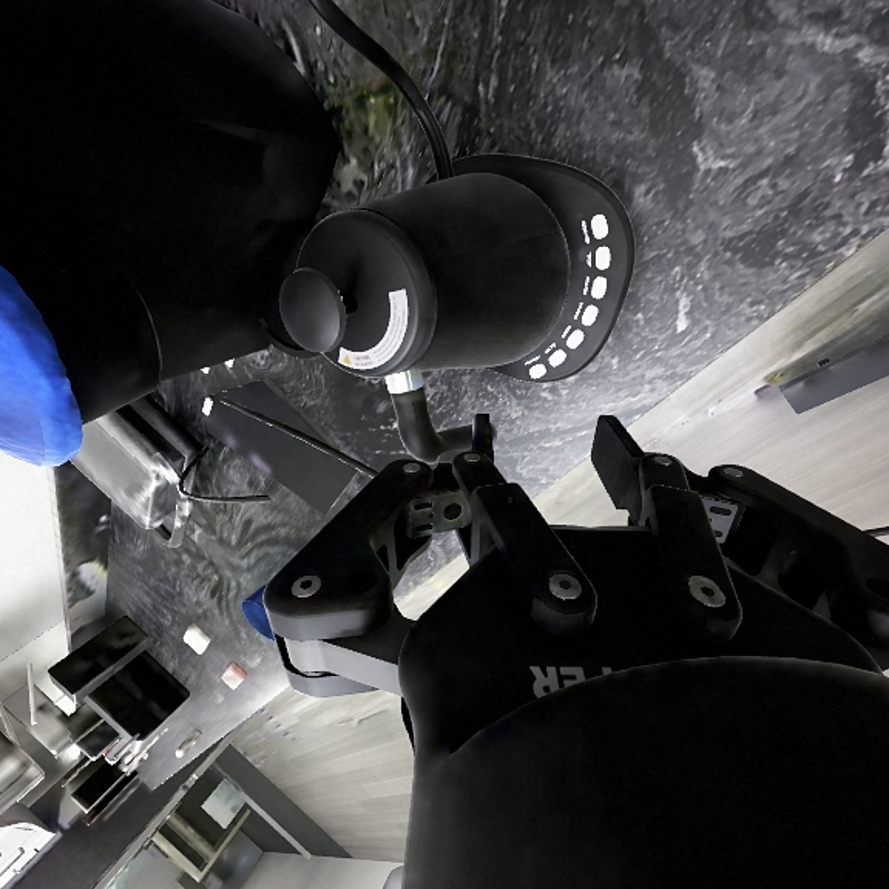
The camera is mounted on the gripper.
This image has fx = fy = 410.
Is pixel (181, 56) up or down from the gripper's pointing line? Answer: up
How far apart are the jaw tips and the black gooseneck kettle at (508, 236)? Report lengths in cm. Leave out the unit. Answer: 12.8
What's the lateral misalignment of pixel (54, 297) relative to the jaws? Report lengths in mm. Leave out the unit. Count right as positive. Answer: -251
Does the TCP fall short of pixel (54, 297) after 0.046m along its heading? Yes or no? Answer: yes
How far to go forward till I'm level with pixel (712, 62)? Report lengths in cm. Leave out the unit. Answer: 17.7
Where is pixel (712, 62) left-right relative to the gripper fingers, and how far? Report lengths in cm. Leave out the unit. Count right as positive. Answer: +11.8
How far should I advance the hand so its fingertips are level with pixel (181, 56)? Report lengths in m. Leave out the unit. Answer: 0.190
